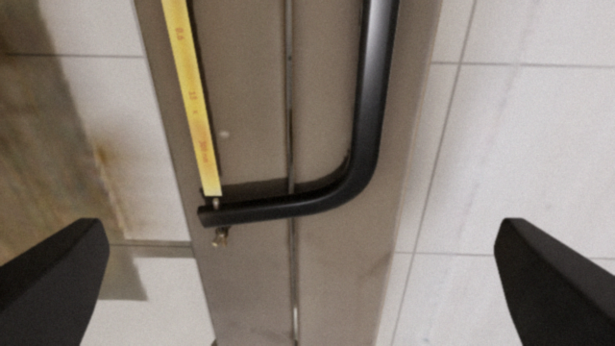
fingers closest to point (257, 134) or point (265, 224) - point (257, 134)
fingers to point (372, 44) forward along the gripper's axis - 22cm
side offset from the fingertips to point (372, 44) - 4cm to the right
